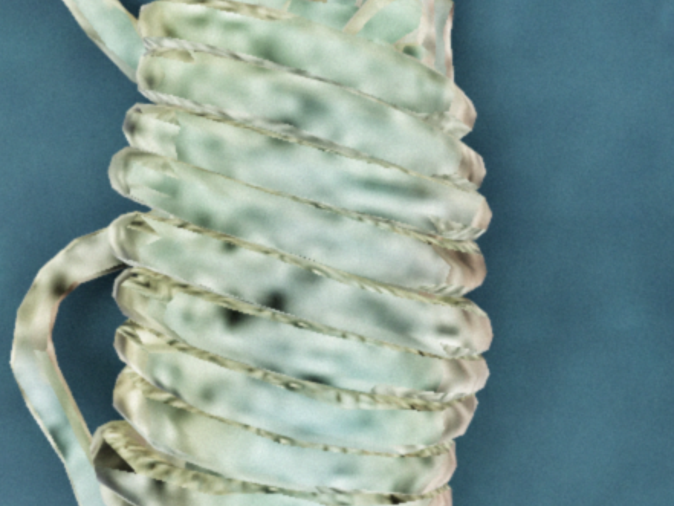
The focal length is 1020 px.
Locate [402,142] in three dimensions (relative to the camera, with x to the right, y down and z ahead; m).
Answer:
(0.008, -0.013, 0.119)

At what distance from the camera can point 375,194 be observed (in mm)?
117

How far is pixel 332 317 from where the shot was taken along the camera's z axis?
0.117 m

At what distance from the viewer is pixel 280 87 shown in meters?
0.115

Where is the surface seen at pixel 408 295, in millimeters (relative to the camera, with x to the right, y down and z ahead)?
(9, 5, 121)

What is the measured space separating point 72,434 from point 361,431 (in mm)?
46

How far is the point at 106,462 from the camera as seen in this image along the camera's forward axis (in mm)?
131

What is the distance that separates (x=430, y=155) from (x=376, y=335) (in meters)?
0.022

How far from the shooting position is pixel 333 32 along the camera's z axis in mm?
118

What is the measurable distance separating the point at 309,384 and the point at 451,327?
0.019 metres

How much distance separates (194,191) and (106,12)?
1.49 inches

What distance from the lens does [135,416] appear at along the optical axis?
0.419 ft

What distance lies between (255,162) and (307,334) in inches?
0.80

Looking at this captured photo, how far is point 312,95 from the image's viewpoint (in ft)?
0.378

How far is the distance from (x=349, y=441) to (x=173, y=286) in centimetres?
2.9

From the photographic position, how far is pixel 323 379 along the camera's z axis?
0.387 ft

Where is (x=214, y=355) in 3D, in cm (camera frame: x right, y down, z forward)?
(-1.5, 1.2, 12.1)

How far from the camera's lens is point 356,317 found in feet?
0.383
